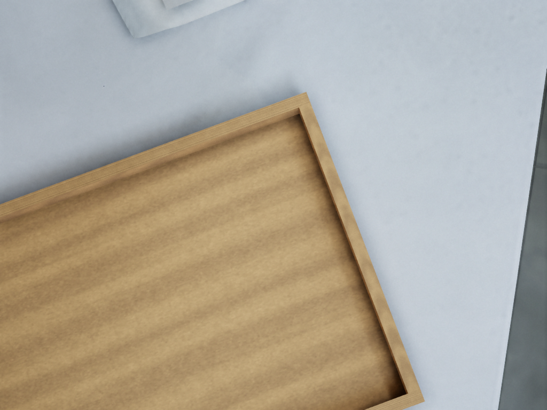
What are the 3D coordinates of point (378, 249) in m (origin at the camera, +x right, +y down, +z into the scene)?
(0.068, 0.029, 0.827)

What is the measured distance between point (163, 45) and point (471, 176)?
0.732 ft

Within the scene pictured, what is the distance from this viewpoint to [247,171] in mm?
831

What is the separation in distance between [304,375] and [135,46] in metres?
0.247

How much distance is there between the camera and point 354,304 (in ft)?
2.669

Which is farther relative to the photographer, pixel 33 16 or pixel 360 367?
pixel 33 16

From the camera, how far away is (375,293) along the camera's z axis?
31.38 inches

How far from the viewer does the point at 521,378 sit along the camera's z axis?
1651mm

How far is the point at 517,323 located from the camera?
5.454ft

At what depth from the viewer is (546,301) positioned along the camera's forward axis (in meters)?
1.665

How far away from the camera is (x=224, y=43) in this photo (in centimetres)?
85.4

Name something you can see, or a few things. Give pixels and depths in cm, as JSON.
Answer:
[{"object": "wooden tray wall", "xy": [230, 126], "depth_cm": 81.9}]

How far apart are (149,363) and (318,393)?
110 mm

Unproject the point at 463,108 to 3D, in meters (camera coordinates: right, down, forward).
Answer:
(0.125, -0.064, 0.839)

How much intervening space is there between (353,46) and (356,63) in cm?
1.2

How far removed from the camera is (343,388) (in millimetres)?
805
